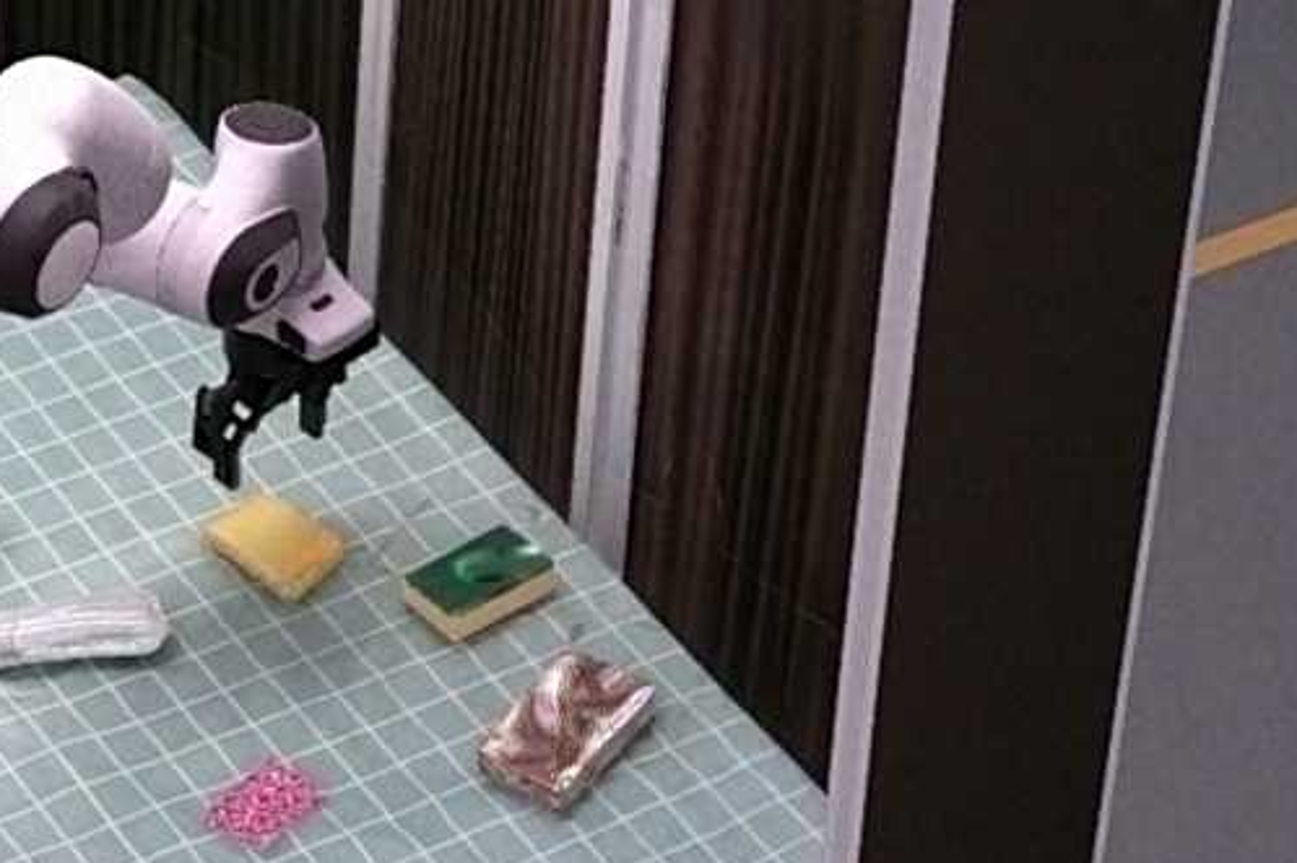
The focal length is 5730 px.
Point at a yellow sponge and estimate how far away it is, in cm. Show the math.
Location: (269, 549)
Endpoints: (229, 512), (324, 576)
Apparent size = sqrt((324 - 229)^2 + (576 - 512)^2) = 115 px
Physical size ≈ 9.7 cm
Distance = focal length * physical size / apparent size = 5730 * 9.7 / 115 = 483.3 cm
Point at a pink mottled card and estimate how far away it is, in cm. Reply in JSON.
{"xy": [240, 814], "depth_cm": 436.9}
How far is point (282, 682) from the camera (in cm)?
449.5
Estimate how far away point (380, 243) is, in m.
5.19
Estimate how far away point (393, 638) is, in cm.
453.4
